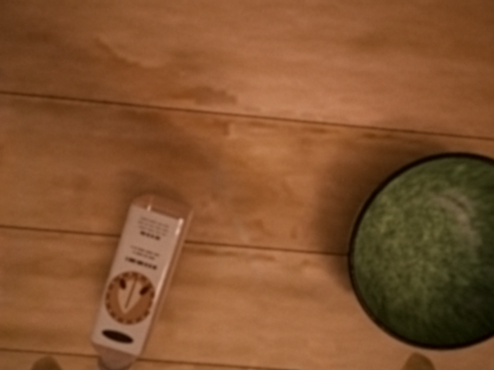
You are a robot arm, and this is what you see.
Give the two-axis move, ignoring depth, that centers the gripper on the bottle seen at (168, 223).

It needs 0.06 m to the left and 0.04 m up.

sideways + vertical offset from gripper axis to the spot at pixel (72, 10)

Go 0.17 m to the left and 0.26 m up.

For a straight-on approach to the spot at pixel (289, 30), what lateral and vertical repositioning does the gripper need first?

Approximately 0.07 m to the right and 0.24 m up.

What does the arm have to do, in the gripper's frame, to bring its fingertips to the spot at pixel (155, 194)?

Should be 0.09 m to the left, 0.06 m up and 0.16 m forward.

How far does the green bowl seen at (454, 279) sit to either side of the jaws?

It's 0.26 m to the right.

How far away along the pointing direction is the bottle seen at (168, 223) from the gripper fingertips?

Roughly 0.11 m.

Still short of the green bowl after the jaws advance 0.1 m straight ahead? (yes/no)

Yes.

